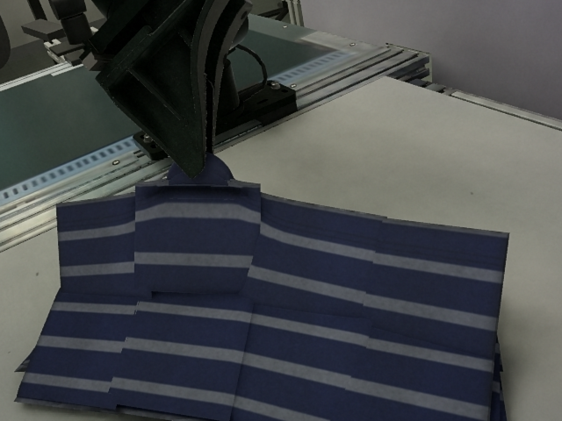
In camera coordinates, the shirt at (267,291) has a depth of 349 mm.
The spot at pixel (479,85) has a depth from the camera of 698 mm.
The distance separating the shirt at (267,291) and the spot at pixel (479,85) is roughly 488 mm.
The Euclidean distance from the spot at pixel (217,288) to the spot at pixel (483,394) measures 173 mm.
